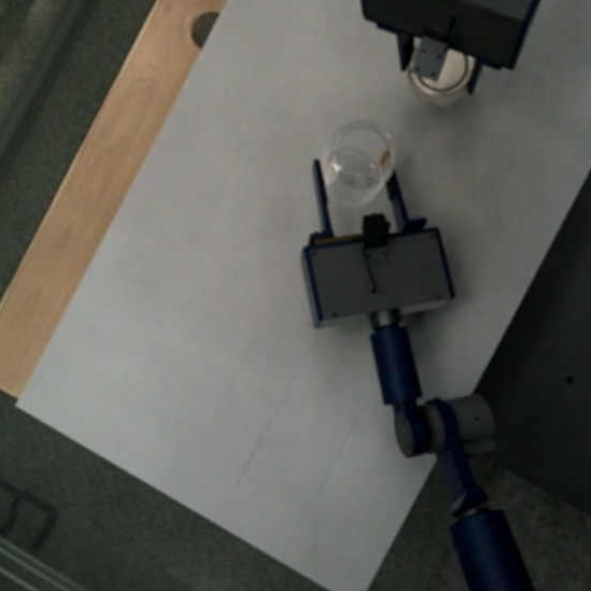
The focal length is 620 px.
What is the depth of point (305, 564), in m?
0.758
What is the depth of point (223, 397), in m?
0.777
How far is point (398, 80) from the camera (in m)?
0.768
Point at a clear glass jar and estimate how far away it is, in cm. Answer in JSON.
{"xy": [351, 155], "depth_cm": 73.6}
